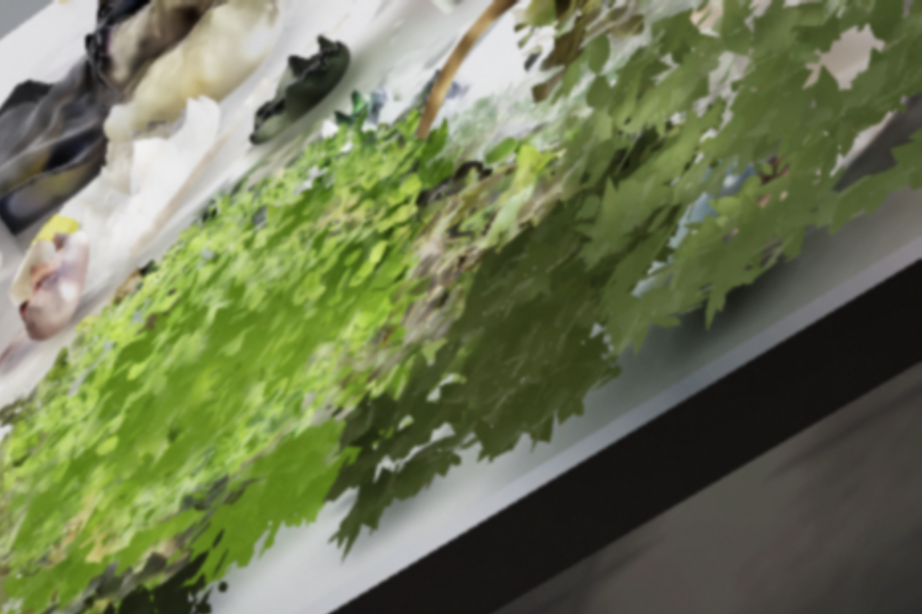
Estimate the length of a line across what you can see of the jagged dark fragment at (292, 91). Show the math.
Real size ≈ 4.9 cm
Edge pixels: (250, 134), (342, 42)
Apparent size = √((342 - 250)² + (134 - 42)²) = 130 px
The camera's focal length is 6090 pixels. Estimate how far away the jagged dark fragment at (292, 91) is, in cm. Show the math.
Depth = focal length · real size / apparent size = 6090 · 4.9 / 130 = 229.5 cm
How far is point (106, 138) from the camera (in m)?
2.40
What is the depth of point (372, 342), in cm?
196.3
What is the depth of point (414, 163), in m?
2.03
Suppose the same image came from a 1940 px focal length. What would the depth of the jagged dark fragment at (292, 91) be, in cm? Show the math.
Depth = focal length · real size / apparent size = 1940 · 4.9 / 130 = 73.1 cm
